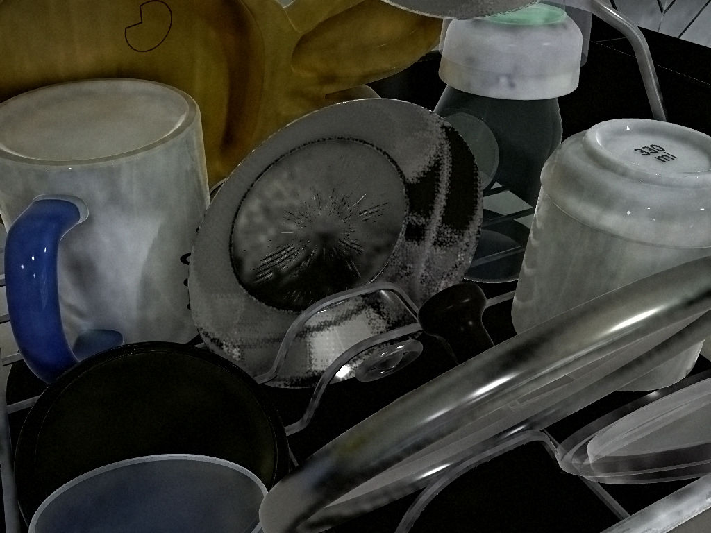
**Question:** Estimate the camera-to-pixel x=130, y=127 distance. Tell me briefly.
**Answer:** Roughly 246mm from the viewpoint.

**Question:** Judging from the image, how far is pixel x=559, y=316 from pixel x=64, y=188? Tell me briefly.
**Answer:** That's roughly 173mm.

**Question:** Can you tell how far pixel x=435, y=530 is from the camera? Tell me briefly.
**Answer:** Pixel x=435, y=530 sits about 264mm away.

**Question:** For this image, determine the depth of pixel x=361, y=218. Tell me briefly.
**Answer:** Looks like 281mm.

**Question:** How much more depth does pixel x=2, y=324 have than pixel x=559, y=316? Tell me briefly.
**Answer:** My estimate is 260mm.

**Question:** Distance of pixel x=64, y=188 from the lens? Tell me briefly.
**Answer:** 216mm from the camera.

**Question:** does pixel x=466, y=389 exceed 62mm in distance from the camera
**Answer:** Yep

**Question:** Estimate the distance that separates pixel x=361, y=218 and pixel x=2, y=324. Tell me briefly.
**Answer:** Close to 240mm.

